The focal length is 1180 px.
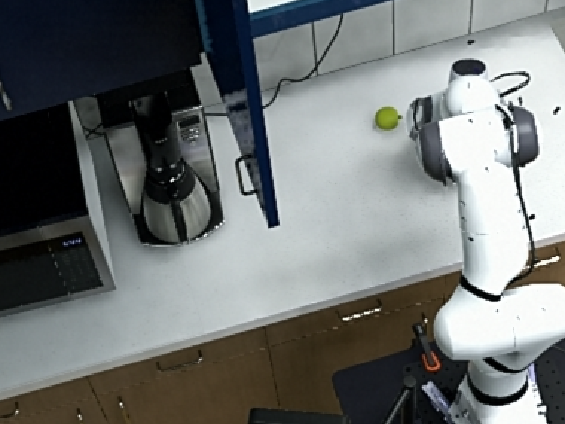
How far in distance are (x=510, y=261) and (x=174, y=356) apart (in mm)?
944

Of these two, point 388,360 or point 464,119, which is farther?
point 388,360

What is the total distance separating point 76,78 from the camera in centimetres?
223.4

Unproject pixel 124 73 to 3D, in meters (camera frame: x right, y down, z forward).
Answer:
(-0.304, -0.266, 2.262)

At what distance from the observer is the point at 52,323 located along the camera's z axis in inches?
104.79

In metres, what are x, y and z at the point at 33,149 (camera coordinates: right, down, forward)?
(-0.537, -0.135, 2.526)

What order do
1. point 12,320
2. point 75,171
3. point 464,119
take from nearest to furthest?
point 464,119 < point 75,171 < point 12,320

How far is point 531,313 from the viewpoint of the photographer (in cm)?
212.2

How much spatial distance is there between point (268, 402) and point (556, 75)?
3.574 feet

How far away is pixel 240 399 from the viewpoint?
9.816 feet

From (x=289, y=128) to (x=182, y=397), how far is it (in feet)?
2.33

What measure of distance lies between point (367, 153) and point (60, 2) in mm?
1017

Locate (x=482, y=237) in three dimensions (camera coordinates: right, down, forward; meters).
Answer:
(0.343, 0.043, 2.066)

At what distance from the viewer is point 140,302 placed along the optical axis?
267.6 centimetres

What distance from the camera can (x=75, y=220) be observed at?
242.1 cm

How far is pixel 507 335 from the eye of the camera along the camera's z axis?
6.959ft

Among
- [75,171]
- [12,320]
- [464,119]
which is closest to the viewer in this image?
[464,119]

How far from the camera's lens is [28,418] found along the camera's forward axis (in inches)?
109.06

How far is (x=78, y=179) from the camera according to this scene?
2471 mm

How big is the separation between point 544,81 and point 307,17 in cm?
86.1

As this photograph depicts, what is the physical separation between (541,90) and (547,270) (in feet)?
1.43
